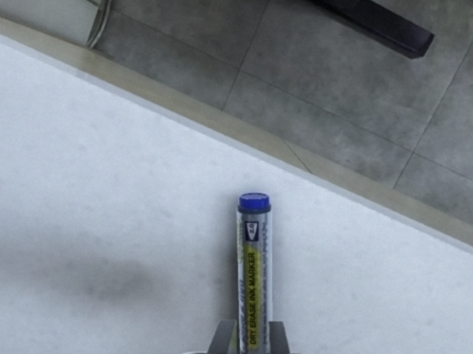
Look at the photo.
how far the blue whiteboard marker @ (258, 215) from gripper fingers Answer: 6 cm.
How far ahead, along the approach direction, is the surface at (399, 330) from the gripper fingers? Answer: 6 cm.
how far should the hand go to the side and up or down to be in front of the surface at (87, 266) Answer: 10 cm to the left; 2 cm up.
In the camera on the hand, the surface at (282, 246) is how much up or down from the gripper center line? Answer: 3 cm up.
